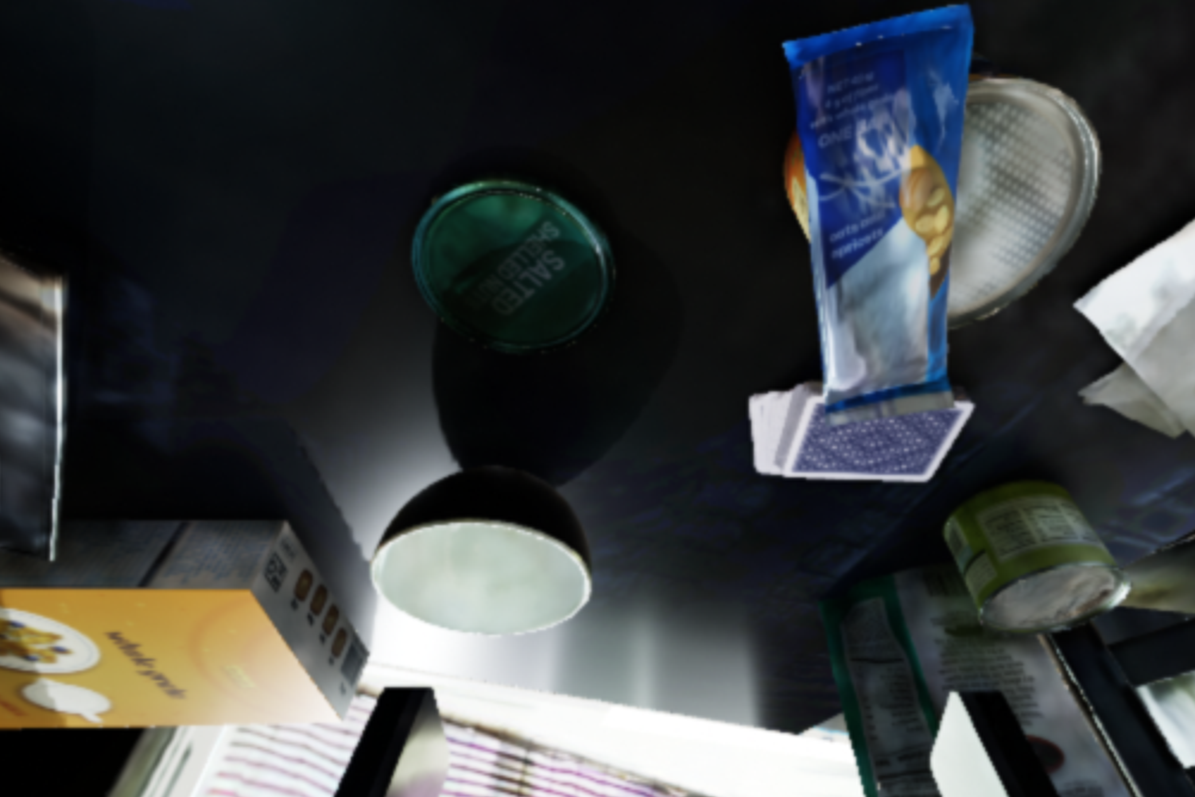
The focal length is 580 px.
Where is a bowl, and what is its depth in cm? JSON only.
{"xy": [473, 571], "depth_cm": 36.1}
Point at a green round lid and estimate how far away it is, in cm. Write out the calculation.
Location: (528, 277)
Endpoints: (421, 217), (606, 309)
Size in the image = sqrt((606 - 421)**2 + (309 - 217)**2) = 207 px
Actual size ~ 8.6 cm
Distance from the camera = focal length * actual size / size in the image = 580 * 8.6 / 207 = 24.1 cm
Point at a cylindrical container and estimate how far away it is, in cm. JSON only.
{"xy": [1048, 106], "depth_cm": 16.5}
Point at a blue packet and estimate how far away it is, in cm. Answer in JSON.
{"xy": [888, 94], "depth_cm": 15.3}
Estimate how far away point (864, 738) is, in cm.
38.5
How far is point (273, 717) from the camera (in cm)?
44.0
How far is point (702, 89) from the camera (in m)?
0.214
